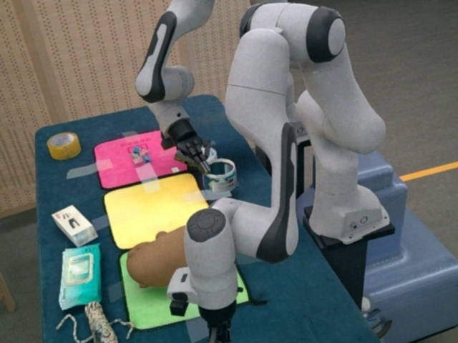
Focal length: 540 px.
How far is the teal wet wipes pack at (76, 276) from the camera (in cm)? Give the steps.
Actual size: about 9.6 cm
Edge pixels: (61, 276), (100, 276)
Size in the image = 100 - 61 = 39 px
Depth = focal length * actual size / size in the image = 540 * 9.6 / 39 = 132.9 cm
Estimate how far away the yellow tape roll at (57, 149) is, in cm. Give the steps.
Actual size: about 9.7 cm
Edge pixels: (50, 150), (78, 141)
Size in the image = sqrt((78 - 50)^2 + (150 - 141)^2) = 29 px
Depth = focal length * actual size / size in the image = 540 * 9.7 / 29 = 180.6 cm
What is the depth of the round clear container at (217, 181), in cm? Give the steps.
Actual size: about 10.0 cm
Edge pixels: (202, 177), (236, 174)
Size in the image = sqrt((236 - 202)^2 + (177 - 174)^2) = 34 px
Depth = focal length * actual size / size in the image = 540 * 10.0 / 34 = 158.8 cm
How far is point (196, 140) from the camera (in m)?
1.603
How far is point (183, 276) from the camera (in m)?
1.015
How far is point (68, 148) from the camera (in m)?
1.827
